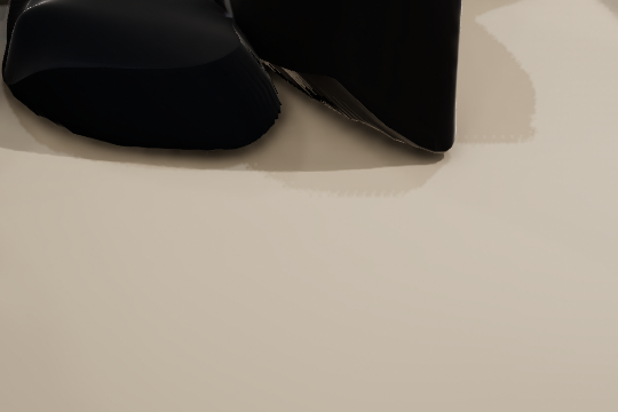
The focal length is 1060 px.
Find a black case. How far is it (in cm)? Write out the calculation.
Location: (128, 42)
Endpoints: (3, 56), (262, 66)
Apparent span = √((262 - 3)² + (66 - 56)²) = 259 px
Real span ≈ 19.8 cm
Depth = focal length · real span / apparent span = 1060 · 19.8 / 259 = 81.0 cm
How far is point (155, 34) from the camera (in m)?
0.800
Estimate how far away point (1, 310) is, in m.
0.621
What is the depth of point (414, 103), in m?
0.764
